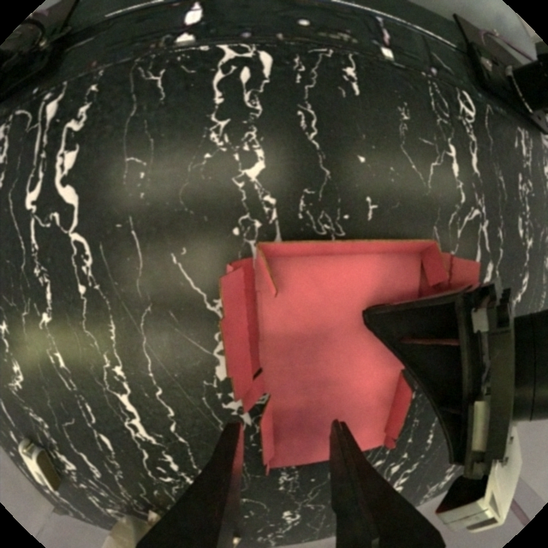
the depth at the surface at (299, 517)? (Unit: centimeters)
Looks like 22.9 cm.
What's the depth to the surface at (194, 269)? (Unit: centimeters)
Its depth is about 15.0 cm.
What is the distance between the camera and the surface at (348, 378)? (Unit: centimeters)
17.7 cm, roughly.
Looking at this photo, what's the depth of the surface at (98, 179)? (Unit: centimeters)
Roughly 13.0 cm.
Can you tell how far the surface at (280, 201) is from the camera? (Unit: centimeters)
Somewhere near 14.9 cm.
